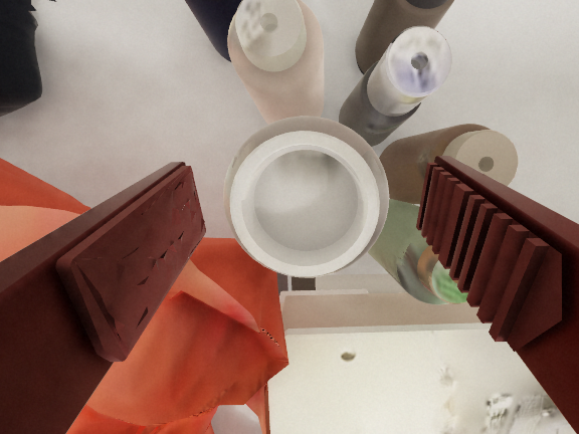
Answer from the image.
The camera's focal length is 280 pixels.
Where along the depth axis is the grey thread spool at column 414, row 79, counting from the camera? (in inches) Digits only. 4.4
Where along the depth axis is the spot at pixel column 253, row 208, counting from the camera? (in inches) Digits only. 3.8
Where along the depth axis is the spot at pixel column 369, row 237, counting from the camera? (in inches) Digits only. 3.1
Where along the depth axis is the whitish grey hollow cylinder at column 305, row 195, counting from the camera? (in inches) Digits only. 3.7
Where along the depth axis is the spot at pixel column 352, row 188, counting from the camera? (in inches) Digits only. 3.7
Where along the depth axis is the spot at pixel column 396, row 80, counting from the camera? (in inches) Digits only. 4.5
